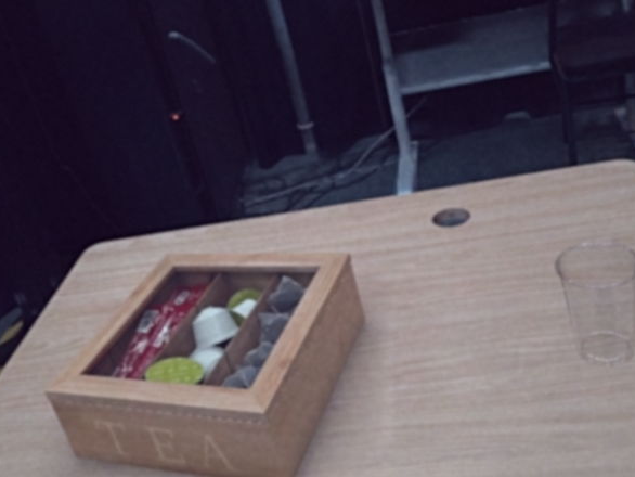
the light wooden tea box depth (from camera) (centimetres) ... 64
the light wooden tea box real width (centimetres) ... 25
